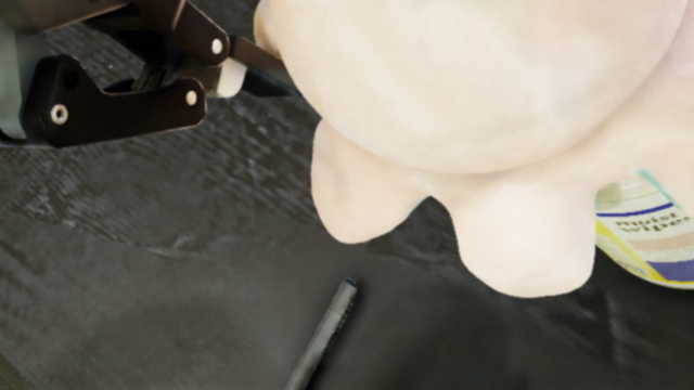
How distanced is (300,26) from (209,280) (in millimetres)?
392

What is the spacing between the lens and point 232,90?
1.220 ft

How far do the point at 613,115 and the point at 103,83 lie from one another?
0.470 metres

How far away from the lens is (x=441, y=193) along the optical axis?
341mm

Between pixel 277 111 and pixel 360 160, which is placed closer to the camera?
pixel 360 160

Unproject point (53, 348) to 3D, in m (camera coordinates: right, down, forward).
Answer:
(-0.167, 0.087, 0.701)

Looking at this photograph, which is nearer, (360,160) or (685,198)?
(685,198)

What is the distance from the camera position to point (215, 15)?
70.8 cm

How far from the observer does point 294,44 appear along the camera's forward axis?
11.72 inches

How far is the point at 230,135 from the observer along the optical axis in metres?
0.685

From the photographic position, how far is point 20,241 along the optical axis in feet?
2.393

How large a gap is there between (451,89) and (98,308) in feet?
1.480

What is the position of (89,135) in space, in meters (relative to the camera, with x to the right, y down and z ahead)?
(-0.067, -0.015, 0.323)

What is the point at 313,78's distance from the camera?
30.0cm

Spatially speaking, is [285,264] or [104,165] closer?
[285,264]

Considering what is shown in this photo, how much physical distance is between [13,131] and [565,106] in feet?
0.465

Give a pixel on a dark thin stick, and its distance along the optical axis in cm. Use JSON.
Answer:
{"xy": [328, 322], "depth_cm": 62.4}

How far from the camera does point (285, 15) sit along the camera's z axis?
0.295 m
